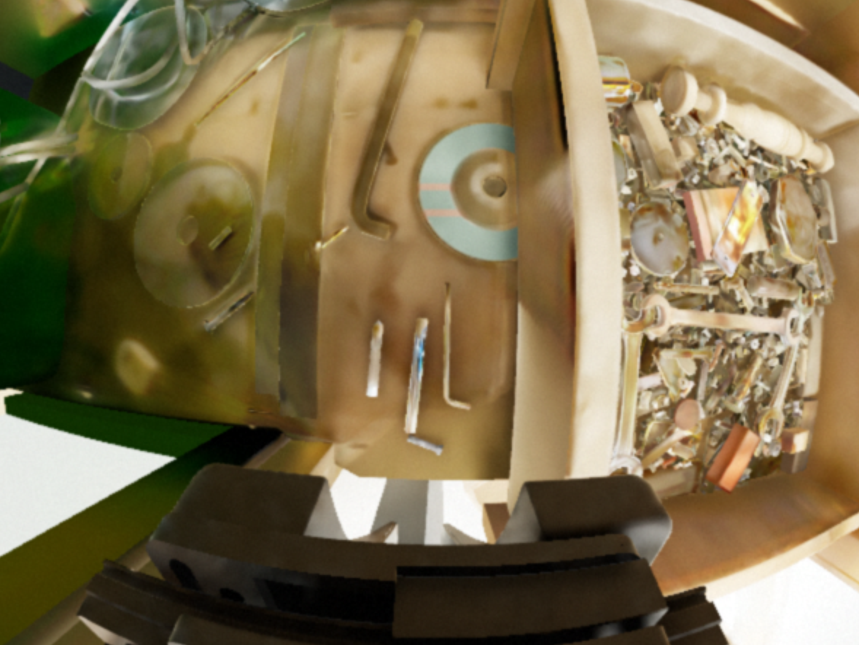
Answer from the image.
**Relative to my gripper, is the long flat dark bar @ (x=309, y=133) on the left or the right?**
left

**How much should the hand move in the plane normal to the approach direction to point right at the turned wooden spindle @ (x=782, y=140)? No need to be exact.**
24 centimeters right, then 19 centimeters up

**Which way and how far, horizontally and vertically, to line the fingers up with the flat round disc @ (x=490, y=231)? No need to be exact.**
4 centimeters right, then 10 centimeters up

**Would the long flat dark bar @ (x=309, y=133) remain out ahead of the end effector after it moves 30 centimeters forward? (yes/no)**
no

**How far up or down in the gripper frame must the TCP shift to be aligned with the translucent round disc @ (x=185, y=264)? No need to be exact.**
8 centimeters up

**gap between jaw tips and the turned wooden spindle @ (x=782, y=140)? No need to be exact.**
approx. 32 centimeters

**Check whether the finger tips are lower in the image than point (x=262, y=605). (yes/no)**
no

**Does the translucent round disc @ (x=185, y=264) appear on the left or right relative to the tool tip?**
left

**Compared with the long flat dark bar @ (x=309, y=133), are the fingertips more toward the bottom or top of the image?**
bottom

